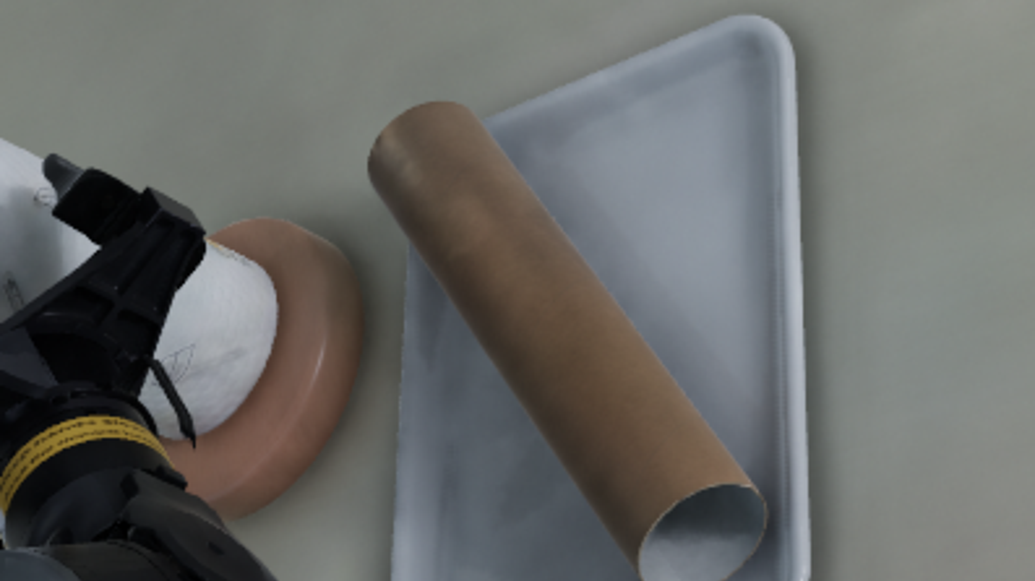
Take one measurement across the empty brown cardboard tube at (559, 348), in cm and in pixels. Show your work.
Real size ≈ 5.0 cm
Edges: (508, 387), (619, 304)
Apparent size = √((619 − 508)² + (387 − 304)²) = 139 px
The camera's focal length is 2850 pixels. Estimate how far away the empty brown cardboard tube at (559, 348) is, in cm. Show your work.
Depth = focal length × real size ÷ apparent size = 2850 × 5.0 ÷ 139 = 102.5 cm
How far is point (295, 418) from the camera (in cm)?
114.8
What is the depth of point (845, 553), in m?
0.98
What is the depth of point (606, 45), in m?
1.17
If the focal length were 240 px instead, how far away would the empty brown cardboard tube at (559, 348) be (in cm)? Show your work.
Depth = focal length × real size ÷ apparent size = 240 × 5.0 ÷ 139 = 8.6 cm
